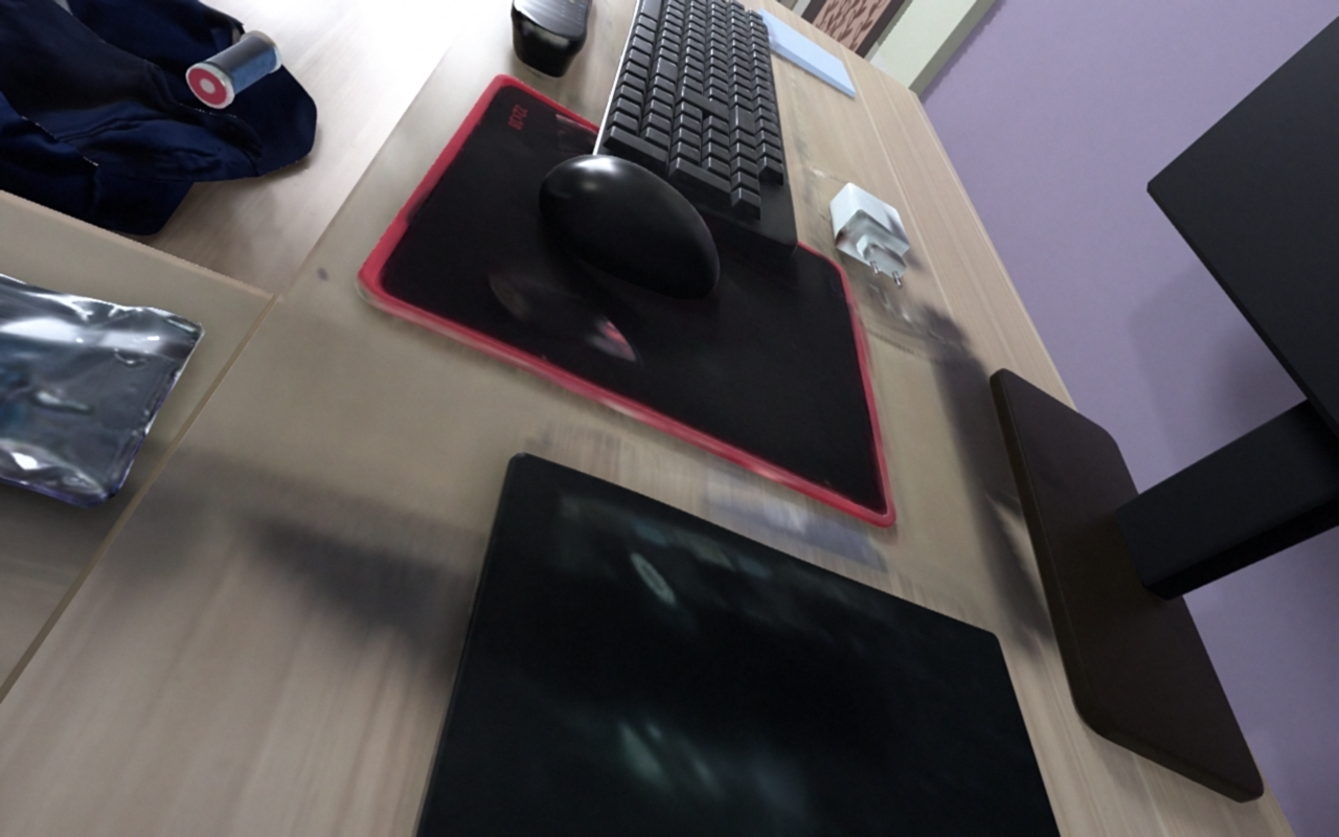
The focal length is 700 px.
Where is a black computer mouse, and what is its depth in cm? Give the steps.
Pixel: (611, 216)
Edges: (543, 179), (719, 267)
Size in the image = sqrt((719 - 543)^2 + (267 - 179)^2) = 197 px
Physical size ≈ 9.2 cm
Depth = focal length * physical size / size in the image = 700 * 9.2 / 197 = 32.7 cm
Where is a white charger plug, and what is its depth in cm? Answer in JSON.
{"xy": [878, 243], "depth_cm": 46.5}
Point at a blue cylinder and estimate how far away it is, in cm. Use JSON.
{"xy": [208, 85], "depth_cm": 34.7}
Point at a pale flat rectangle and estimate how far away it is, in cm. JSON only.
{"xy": [779, 31], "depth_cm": 72.8}
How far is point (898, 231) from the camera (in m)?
0.481
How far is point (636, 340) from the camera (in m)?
0.305
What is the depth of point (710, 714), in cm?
19.8
